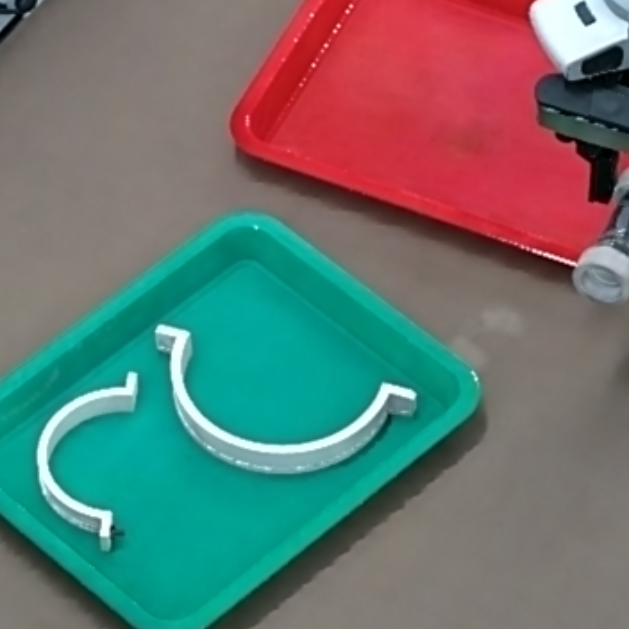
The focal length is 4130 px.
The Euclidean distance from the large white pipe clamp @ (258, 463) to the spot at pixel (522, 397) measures 21 cm.
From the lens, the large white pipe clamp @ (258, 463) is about 300 cm away.
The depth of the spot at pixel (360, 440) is 302 cm.
